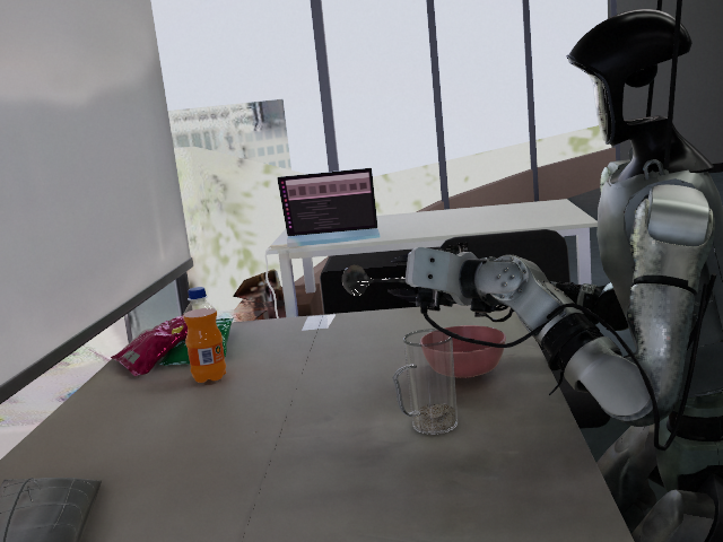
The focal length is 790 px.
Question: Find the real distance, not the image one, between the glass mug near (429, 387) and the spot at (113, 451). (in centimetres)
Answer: About 45 cm.

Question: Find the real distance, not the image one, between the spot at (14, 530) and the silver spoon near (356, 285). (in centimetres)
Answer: About 51 cm.

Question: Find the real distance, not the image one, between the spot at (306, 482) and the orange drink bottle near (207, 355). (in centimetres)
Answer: About 42 cm.

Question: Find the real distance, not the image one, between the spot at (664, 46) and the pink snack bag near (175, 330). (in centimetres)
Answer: About 99 cm.

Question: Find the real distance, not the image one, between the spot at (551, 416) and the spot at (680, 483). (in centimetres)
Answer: About 18 cm.

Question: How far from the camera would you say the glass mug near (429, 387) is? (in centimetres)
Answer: About 102 cm.

